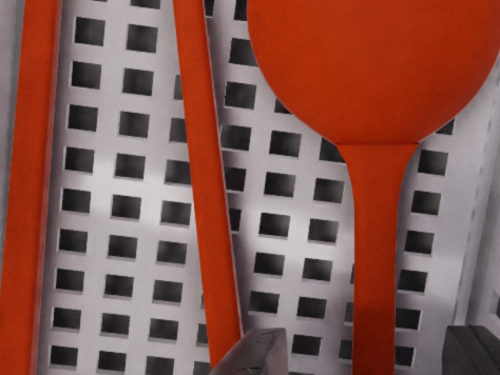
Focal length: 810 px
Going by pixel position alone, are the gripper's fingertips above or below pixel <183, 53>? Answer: In the image, the gripper's fingertips are below pixel <183, 53>.
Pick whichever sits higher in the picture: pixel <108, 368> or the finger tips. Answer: The finger tips are higher in the picture.
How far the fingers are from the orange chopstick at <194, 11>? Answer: It measures 5 centimetres.
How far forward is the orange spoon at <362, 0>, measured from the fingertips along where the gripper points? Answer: Around 3 centimetres to go.
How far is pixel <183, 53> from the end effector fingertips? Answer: 5 centimetres away.
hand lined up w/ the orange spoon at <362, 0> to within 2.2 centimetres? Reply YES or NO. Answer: NO
